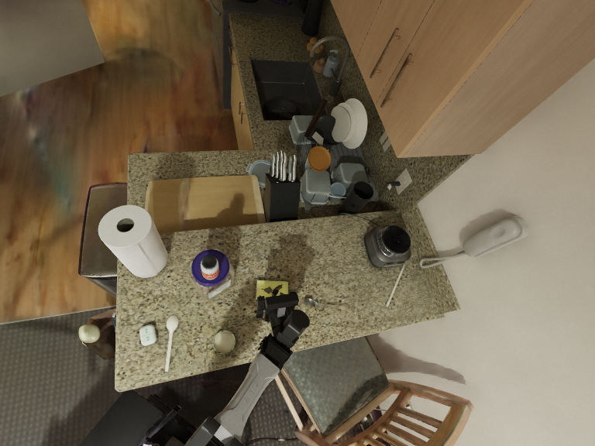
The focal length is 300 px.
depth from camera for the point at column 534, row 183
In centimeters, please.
I'd estimate 84.7 centimeters.
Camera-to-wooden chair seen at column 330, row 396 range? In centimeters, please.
It's roughly 131.1 centimeters from the lens.
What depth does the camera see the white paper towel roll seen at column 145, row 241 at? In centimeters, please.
Its depth is about 84.7 centimeters.
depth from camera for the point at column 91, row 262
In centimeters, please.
132.3 centimeters from the camera.
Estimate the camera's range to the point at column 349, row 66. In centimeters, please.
Roughly 172.8 centimeters from the viewpoint.
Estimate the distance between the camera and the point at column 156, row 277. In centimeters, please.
105.8 centimeters.
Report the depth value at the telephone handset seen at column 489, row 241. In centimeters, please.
The camera is 92.9 centimeters from the telephone handset seen at column 489, row 241.
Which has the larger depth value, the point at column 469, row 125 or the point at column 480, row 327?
the point at column 480, row 327
